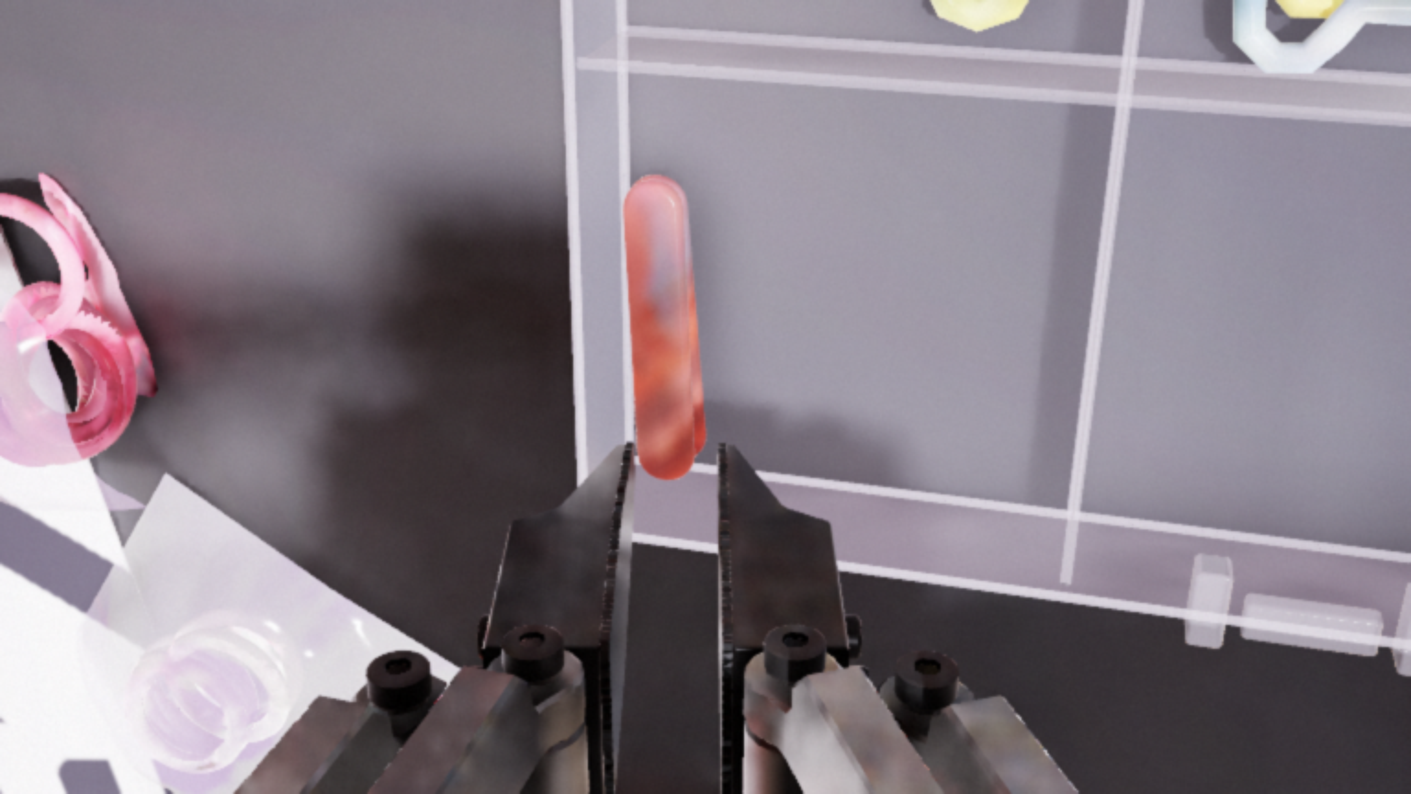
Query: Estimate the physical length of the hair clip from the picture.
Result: 0.045 m.
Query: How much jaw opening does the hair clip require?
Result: 0.010 m.
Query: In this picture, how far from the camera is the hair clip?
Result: 0.224 m.
